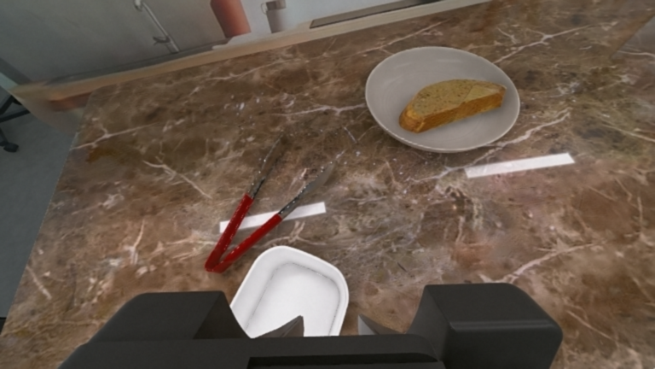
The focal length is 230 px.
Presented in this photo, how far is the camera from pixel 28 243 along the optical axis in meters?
1.204

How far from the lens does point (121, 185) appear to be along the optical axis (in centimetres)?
41.3

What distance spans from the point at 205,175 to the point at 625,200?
2.093 feet

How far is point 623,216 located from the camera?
0.319 m

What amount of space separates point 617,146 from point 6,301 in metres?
2.137

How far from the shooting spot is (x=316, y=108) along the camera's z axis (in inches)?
18.15

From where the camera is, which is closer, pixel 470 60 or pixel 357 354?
pixel 357 354

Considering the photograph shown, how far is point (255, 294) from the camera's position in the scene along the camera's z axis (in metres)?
0.292

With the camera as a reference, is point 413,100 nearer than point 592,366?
No

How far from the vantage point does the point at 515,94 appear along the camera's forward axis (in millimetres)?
389

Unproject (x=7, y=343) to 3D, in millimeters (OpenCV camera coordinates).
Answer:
(-421, 209, 308)

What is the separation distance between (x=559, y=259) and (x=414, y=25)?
0.553 meters

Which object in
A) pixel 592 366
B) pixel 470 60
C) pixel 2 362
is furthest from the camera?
pixel 470 60

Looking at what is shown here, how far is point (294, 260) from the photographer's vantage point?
1.019 ft

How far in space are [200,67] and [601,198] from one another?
78.2 cm

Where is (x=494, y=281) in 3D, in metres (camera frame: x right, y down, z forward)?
(0.210, 0.122, 0.296)

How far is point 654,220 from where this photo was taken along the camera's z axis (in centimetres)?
31.4
